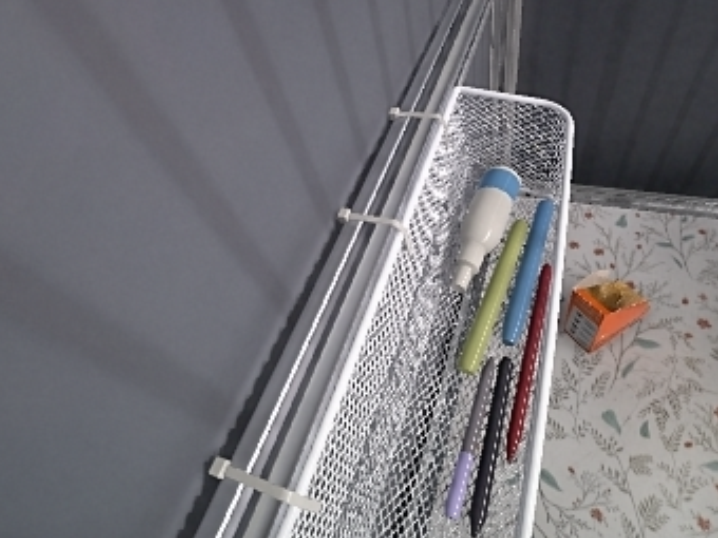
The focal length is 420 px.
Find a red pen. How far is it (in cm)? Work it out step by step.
Position in the image: (526, 359)
Edge pixels: (508, 461), (548, 263)
Span in the image = sqrt((548 - 508)**2 + (461 - 263)**2) = 202 px
Real span ~ 14.2 cm
Distance from the camera = focal length * real span / span in the image = 420 * 14.2 / 202 = 29.5 cm
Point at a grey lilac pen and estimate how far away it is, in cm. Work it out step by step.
Position in the image: (455, 498)
Edge pixels: (450, 518), (490, 356)
Span in the image = sqrt((490 - 450)**2 + (518 - 356)**2) = 167 px
Real span ~ 9.7 cm
Distance from the camera = focal length * real span / span in the image = 420 * 9.7 / 167 = 24.4 cm
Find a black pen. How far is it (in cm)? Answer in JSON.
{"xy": [480, 492], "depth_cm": 23.6}
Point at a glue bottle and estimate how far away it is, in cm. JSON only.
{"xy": [480, 239], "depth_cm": 31.5}
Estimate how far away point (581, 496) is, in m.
0.525
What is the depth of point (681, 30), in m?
0.589
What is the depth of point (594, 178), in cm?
84.8
